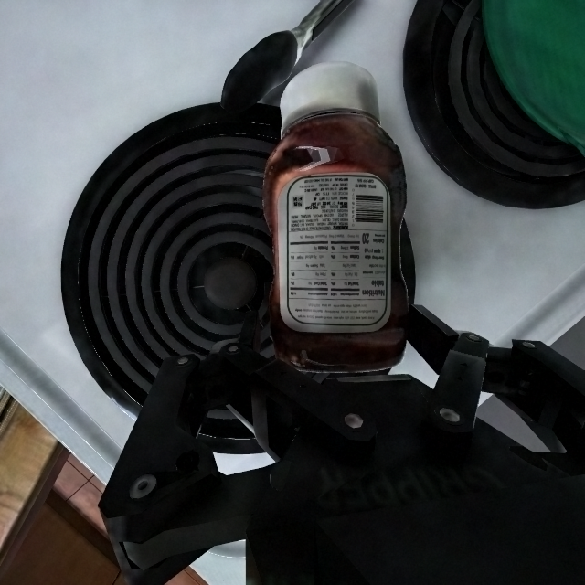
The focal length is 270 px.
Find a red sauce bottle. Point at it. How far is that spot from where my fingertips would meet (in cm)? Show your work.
Where the fingertips would meet: pixel (329, 312), depth ≈ 17.1 cm
Red sauce bottle: pixel (331, 292), depth ≈ 13.3 cm
Forward = object depth - fingertip depth = 13.3 - 17.1 = -3.8 cm
Right of the fingertips ≈ -0.4 cm
Down from the fingertips ≈ -1.3 cm
Distance = √(forward² + right² + down²) = √((-3.8)² + (-0.4)² + (-1.3)²) = 4.0 cm
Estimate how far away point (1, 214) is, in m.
0.190
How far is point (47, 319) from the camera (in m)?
0.194
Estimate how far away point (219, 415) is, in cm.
19.0
